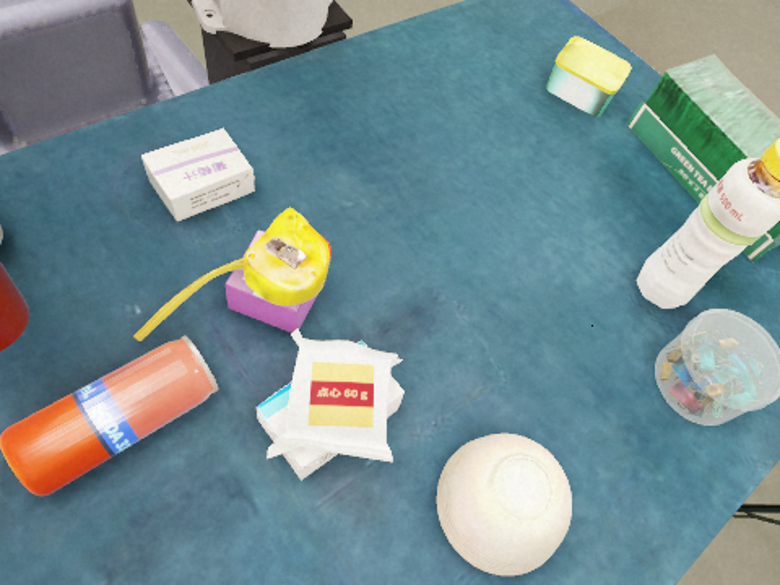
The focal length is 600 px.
* **the orange drink can at [75, 450] width (real):** 6 cm.
* **the white bottle at [735, 203] width (real):** 6 cm.
* **lens-to-white packaged snack distance:** 47 cm.
* **distance the orange drink can at [75, 450] to the white bottle at [735, 203]:** 57 cm.
* **nearest pick (the white bottle at [735, 203], the orange drink can at [75, 450]):** The orange drink can.
